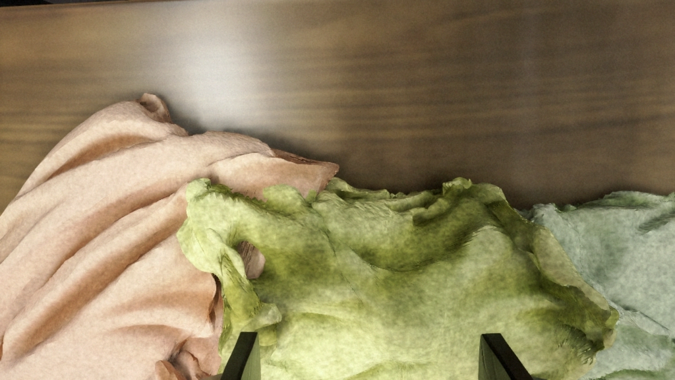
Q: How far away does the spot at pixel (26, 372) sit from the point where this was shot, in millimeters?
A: Roughly 210 mm from the viewpoint.
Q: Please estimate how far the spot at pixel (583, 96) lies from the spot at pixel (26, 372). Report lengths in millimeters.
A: About 297 mm.
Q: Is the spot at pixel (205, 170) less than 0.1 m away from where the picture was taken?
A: Nope
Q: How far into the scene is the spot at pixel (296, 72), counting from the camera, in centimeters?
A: Maybe 23.2 cm.
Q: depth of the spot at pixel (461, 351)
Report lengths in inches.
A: Roughly 8.3 in from the viewpoint.
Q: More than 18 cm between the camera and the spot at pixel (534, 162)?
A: Yep
